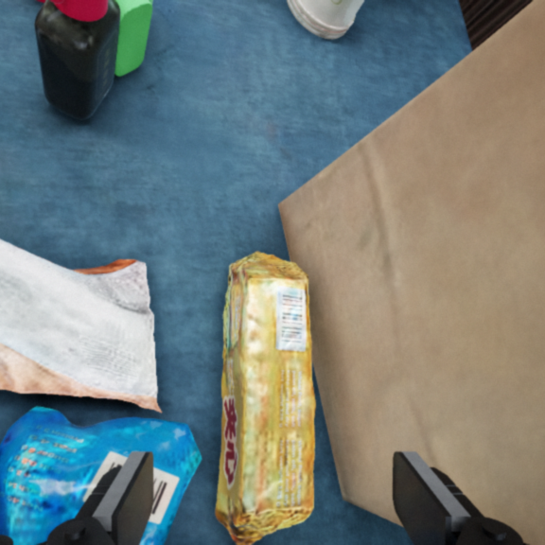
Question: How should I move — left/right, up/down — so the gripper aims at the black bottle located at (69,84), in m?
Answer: Left: 0.118 metres and up: 0.183 metres

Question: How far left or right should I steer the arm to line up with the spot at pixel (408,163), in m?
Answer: Right: 0.073 metres

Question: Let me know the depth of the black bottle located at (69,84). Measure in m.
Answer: About 0.237 metres

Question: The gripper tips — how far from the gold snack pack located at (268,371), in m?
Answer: About 0.085 metres

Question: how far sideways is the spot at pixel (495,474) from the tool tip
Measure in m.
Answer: Right: 0.093 metres

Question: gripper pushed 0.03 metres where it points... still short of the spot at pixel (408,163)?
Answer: Yes

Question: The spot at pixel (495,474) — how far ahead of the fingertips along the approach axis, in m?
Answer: About 0.016 metres

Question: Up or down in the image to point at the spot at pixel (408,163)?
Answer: Up

